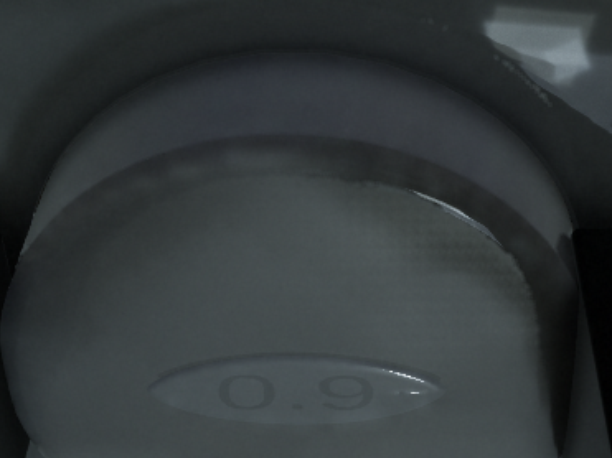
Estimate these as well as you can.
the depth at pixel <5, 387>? Around 115 millimetres
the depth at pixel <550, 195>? Around 112 millimetres
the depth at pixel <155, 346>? Around 111 millimetres
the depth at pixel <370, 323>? Around 108 millimetres
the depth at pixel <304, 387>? Around 113 millimetres
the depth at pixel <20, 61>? Around 109 millimetres
